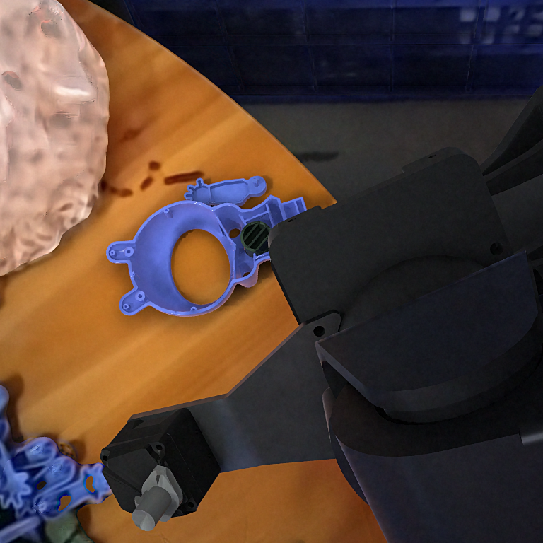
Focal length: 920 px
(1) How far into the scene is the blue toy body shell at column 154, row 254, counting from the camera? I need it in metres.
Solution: 0.496 metres
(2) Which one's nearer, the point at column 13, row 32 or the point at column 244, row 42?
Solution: The point at column 13, row 32
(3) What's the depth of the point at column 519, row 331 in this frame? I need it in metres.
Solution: 0.177 metres
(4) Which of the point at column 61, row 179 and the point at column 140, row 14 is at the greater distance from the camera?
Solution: The point at column 140, row 14
